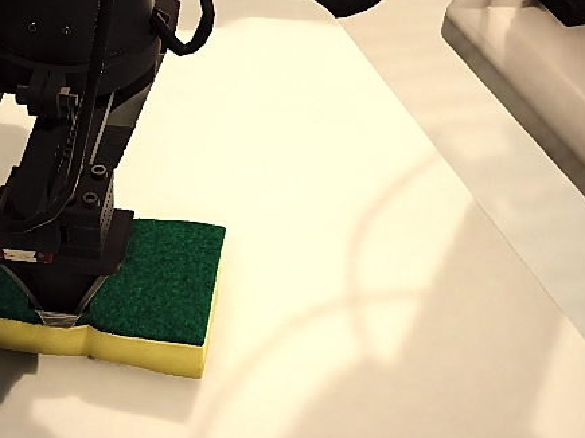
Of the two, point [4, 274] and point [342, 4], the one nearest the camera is point [4, 274].
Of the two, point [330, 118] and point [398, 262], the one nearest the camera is point [398, 262].
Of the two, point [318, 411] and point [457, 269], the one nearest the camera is point [318, 411].
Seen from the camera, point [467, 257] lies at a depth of 0.48 meters.
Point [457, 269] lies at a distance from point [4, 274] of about 0.22 meters.
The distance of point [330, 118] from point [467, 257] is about 0.13 meters.
